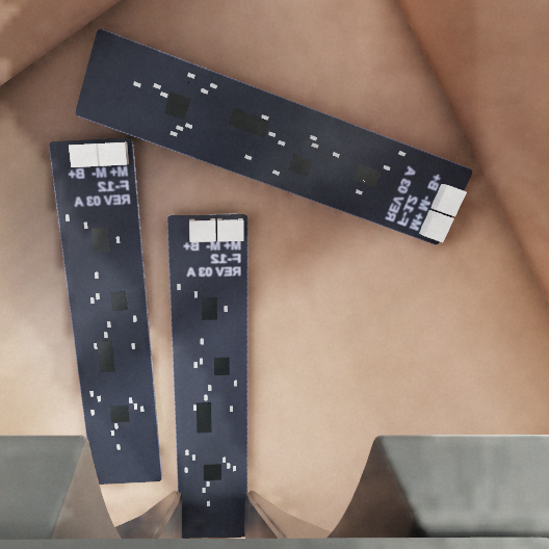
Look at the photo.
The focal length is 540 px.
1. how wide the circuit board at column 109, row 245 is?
0.020 meters
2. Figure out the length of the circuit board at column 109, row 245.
0.093 meters
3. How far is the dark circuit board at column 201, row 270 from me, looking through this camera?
0.135 meters
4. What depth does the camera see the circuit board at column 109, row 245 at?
0.133 meters
